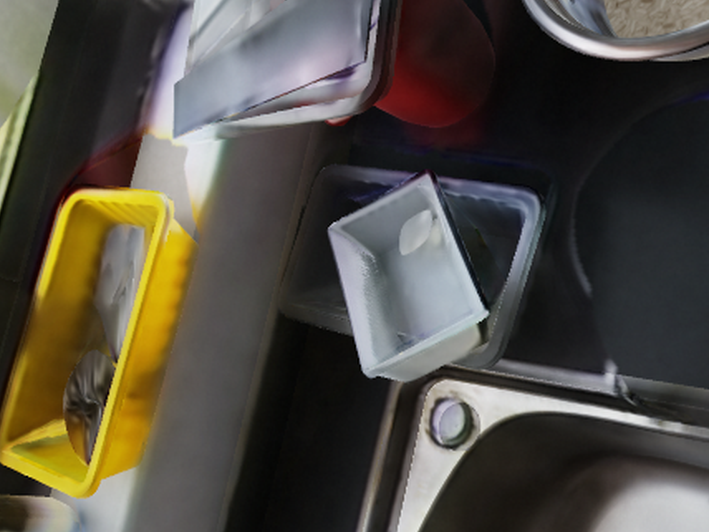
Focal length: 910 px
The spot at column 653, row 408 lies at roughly 23in from the camera.
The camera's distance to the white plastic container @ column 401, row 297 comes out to 27in.
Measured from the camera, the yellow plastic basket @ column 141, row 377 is 25in away.
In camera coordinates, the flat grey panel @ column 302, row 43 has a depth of 24in.
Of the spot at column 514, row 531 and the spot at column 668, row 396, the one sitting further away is the spot at column 514, row 531.
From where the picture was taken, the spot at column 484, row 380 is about 27in away.
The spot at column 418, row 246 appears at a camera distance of 27in.
